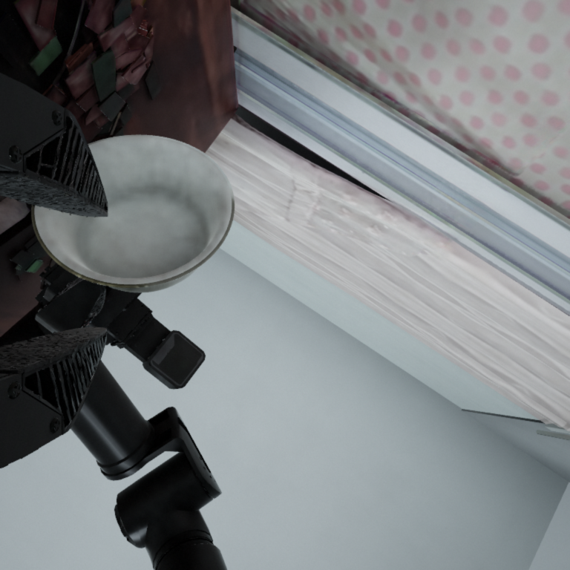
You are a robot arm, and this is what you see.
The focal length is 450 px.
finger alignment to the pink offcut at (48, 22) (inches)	left by 6.1, up by 9.1
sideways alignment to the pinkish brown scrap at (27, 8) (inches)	left by 6.2
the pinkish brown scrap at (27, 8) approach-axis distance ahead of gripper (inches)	7.6
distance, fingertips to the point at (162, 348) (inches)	10.5
